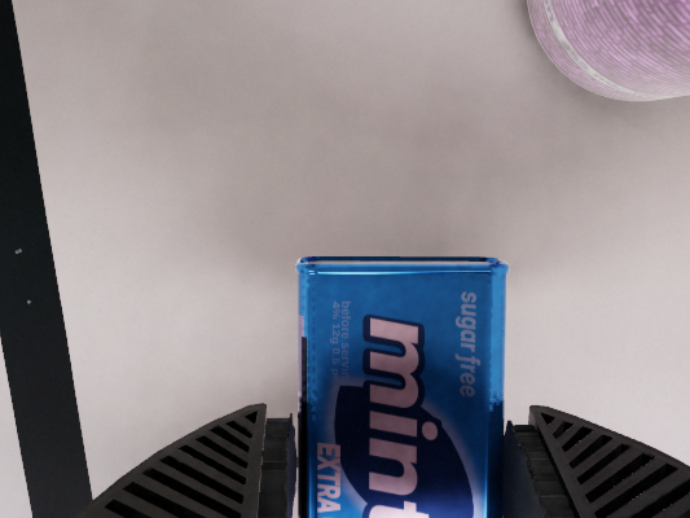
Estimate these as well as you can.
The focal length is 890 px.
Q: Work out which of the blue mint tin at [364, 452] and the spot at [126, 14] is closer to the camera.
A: blue mint tin at [364, 452]
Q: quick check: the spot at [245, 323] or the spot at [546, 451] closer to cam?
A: spot at [546, 451]
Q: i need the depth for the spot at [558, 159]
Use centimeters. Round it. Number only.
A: 23
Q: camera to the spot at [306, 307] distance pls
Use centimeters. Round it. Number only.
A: 16
